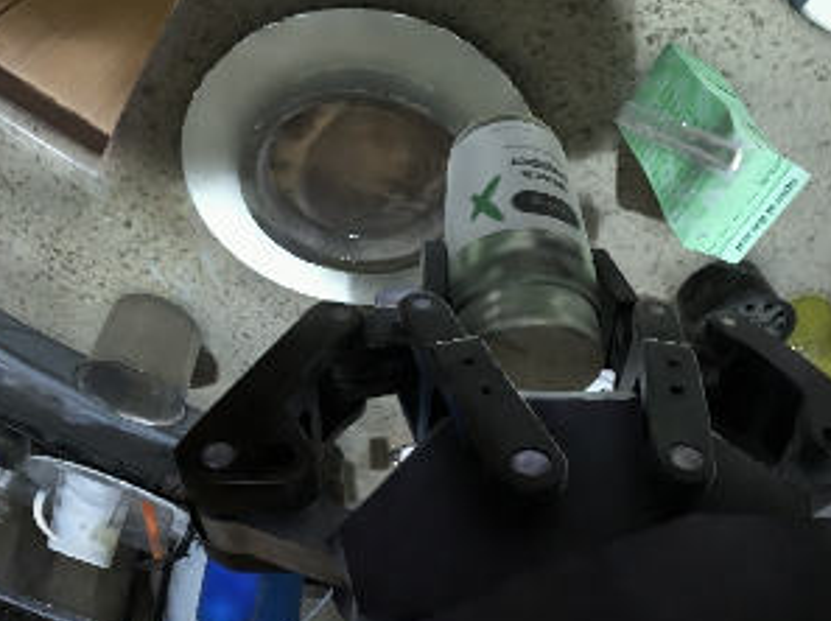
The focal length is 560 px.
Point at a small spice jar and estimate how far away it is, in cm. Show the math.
Pixel: (513, 191)
Edge pixels: (445, 212), (578, 207)
Size in the image = √((578 - 445)² + (212 - 207)²) = 133 px
Real size ≈ 4.1 cm
Distance = focal length · real size / size in the image = 560 · 4.1 / 133 = 17.3 cm
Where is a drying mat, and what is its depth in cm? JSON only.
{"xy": [46, 348], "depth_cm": 51.9}
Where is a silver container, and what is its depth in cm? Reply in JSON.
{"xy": [124, 359], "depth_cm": 39.1}
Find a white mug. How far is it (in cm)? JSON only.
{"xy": [71, 535], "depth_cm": 51.0}
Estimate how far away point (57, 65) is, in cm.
40.7
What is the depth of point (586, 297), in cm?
13.6
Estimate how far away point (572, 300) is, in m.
0.131
